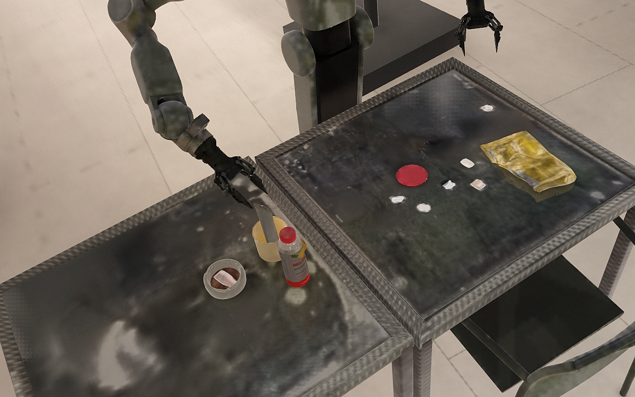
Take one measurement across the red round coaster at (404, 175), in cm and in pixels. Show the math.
Real size ≈ 9.0 cm
Edge pixels: (395, 175), (427, 175)
Apparent size = 427 − 395 = 32 px
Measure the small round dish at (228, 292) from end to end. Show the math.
Real size ≈ 10.5 cm
Edge pixels: (205, 288), (244, 269)
Apparent size = √((244 − 205)² + (288 − 269)²) = 43 px
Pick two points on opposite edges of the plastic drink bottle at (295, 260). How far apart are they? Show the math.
Real size ≈ 5.8 cm
Edge pixels: (282, 264), (306, 258)
Apparent size = √((306 − 282)² + (264 − 258)²) = 25 px
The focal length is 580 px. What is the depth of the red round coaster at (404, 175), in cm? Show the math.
Distance from the camera = focal length × real size / apparent size = 580 × 9.0 / 32 = 163.1 cm
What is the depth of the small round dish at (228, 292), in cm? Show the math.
Distance from the camera = focal length × real size / apparent size = 580 × 10.5 / 43 = 141.6 cm
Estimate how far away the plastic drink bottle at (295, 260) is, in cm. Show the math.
Distance from the camera = focal length × real size / apparent size = 580 × 5.8 / 25 = 134.6 cm
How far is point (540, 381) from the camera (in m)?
1.35
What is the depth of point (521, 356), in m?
1.55
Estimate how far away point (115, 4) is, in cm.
154.3
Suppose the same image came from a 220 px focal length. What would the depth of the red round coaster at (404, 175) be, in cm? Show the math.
Distance from the camera = focal length × real size / apparent size = 220 × 9.0 / 32 = 61.9 cm
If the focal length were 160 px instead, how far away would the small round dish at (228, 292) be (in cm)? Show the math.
Distance from the camera = focal length × real size / apparent size = 160 × 10.5 / 43 = 39.1 cm
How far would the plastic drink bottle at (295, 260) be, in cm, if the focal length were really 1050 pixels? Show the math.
Distance from the camera = focal length × real size / apparent size = 1050 × 5.8 / 25 = 243.6 cm
